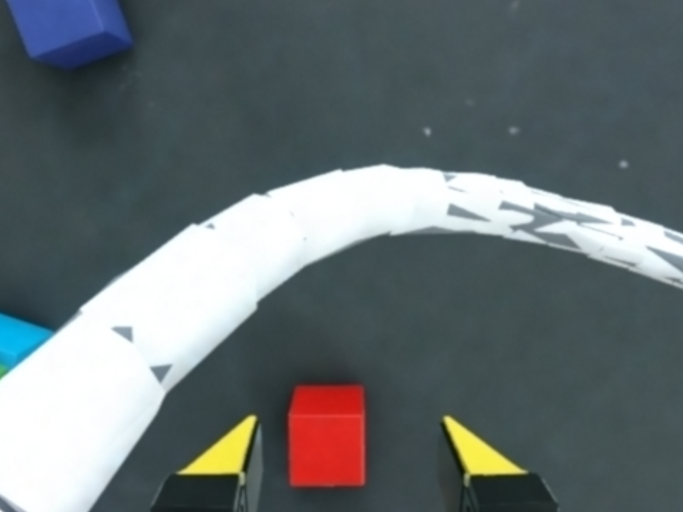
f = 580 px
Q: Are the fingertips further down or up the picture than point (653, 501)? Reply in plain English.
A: In the picture, the fingertips appear further up.
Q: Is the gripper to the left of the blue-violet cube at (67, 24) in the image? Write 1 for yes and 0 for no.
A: 0
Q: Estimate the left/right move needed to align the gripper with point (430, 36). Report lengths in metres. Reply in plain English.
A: The left/right displacement of point (430, 36) relative to the tool tip is 0.03 m to the right.
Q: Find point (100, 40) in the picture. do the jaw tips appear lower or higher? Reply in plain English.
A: In the picture, the jaw tips appear lower than point (100, 40).
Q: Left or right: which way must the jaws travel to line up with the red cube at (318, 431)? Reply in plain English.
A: Measured against the claw, the red cube at (318, 431) lies left.
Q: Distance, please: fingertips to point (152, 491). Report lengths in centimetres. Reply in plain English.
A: The gap from the gripper tips to point (152, 491) is around 13 cm.
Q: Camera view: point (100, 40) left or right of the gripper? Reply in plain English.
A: Relative to the end effector, point (100, 40) falls on the left.
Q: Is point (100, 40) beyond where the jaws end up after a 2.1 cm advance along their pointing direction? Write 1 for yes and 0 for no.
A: 1
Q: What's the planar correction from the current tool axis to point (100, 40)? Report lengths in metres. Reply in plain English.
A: The alignment correction needed for point (100, 40) in gripper coordinates is 0.10 m to the left and 0.14 m up.
